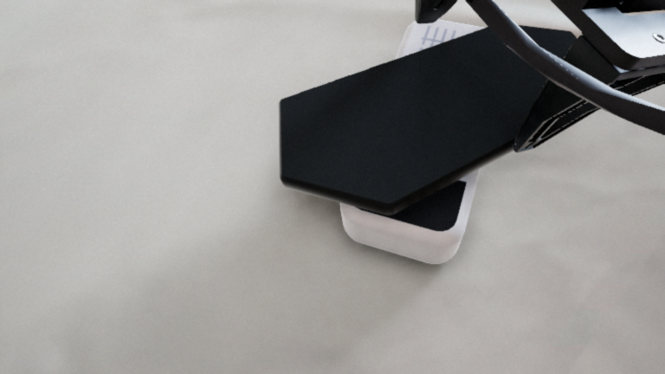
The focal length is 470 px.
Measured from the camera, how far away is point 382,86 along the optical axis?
10.59 inches

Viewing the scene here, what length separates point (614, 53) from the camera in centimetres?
15.3

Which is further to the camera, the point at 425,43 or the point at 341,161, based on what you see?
the point at 425,43

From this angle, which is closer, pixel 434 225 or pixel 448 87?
pixel 434 225

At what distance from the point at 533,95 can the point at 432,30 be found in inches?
3.22

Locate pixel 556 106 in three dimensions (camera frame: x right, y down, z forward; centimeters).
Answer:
(9.1, -3.2, 18.9)

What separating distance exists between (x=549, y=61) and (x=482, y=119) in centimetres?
12.8

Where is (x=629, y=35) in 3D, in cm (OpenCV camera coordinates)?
(10.1, -5.1, 15.8)

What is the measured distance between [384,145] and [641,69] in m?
0.120

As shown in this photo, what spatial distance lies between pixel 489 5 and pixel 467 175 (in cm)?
12.0

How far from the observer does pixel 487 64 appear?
270 millimetres

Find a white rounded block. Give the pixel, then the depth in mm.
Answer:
(433,220), 237 mm

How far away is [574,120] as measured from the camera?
0.225 metres

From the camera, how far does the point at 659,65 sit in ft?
0.533

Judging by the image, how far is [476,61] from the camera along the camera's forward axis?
0.272 meters

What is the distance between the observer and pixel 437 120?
0.254 meters

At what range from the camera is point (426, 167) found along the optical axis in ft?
0.788

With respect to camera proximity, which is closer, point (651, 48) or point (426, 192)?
point (651, 48)
